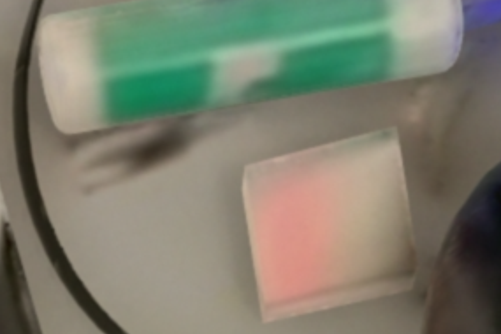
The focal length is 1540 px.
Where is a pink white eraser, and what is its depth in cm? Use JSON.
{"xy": [352, 236], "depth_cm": 23.9}
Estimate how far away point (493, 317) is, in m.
0.20
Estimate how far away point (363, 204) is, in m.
0.24
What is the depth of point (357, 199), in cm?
24.3
